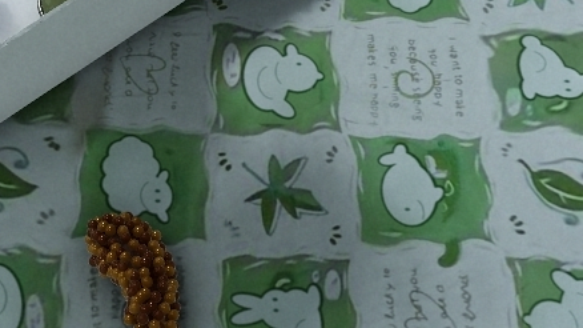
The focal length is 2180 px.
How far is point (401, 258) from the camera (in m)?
0.748
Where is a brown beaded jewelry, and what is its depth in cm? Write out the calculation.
Position in the image: (147, 267)
Opposite edges: (114, 283), (171, 255)
Size in pixels = √((171 − 114)² + (283 − 255)²) = 64 px
Actual size ≈ 2.3 cm
Depth = focal length × actual size / size in pixels = 2180 × 2.3 / 64 = 78.3 cm
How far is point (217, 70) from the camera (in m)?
0.799
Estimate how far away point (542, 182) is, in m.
0.762
